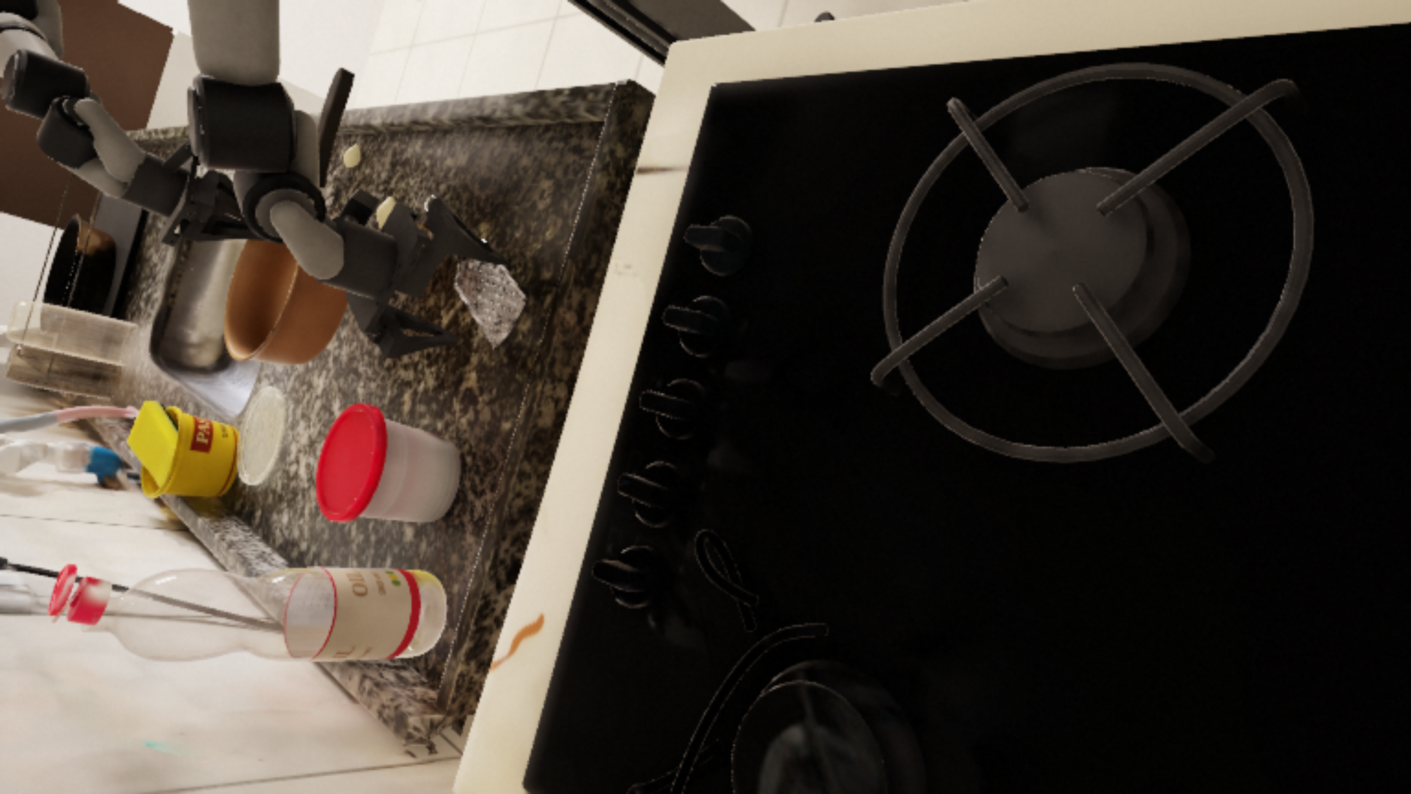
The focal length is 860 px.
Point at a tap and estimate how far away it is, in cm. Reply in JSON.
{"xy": [114, 467], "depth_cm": 124.2}
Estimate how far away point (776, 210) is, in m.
0.543
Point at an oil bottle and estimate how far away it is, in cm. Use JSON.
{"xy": [397, 623], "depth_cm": 74.5}
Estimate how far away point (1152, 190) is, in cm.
38.6
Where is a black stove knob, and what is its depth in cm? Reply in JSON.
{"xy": [642, 574], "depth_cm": 53.2}
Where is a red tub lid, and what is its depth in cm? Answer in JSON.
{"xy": [338, 480], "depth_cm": 78.7}
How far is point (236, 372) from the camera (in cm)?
157.9
